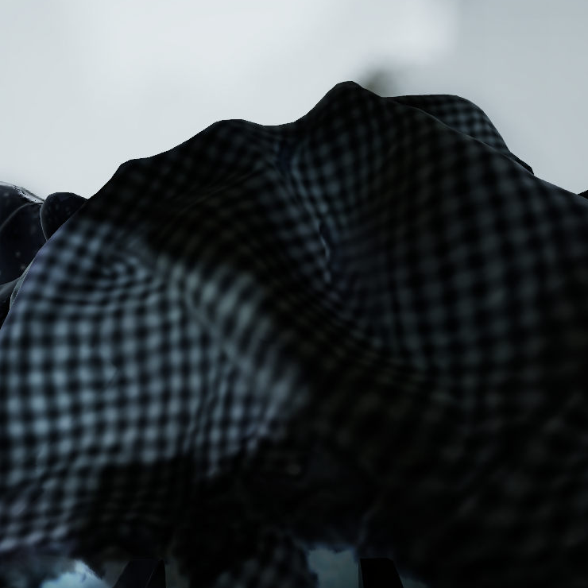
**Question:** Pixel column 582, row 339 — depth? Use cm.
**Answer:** 9.4 centimeters

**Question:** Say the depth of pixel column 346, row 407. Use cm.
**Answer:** 11.9 centimeters

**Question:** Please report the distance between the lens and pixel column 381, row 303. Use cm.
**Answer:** 12.7 centimeters

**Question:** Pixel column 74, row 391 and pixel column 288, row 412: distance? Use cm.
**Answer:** 5.9 centimeters

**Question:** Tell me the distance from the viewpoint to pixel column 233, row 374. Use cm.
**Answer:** 14.6 centimeters

